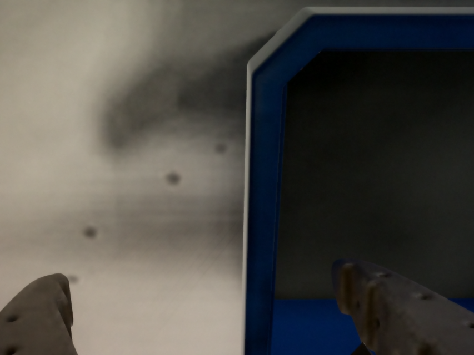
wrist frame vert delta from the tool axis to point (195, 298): down 39 mm
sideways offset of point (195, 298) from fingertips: left 18 mm
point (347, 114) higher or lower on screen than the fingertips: higher
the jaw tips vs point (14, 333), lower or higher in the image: higher
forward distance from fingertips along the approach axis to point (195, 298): 58 mm
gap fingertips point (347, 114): 59 mm
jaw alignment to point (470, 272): right 77 mm and down 27 mm
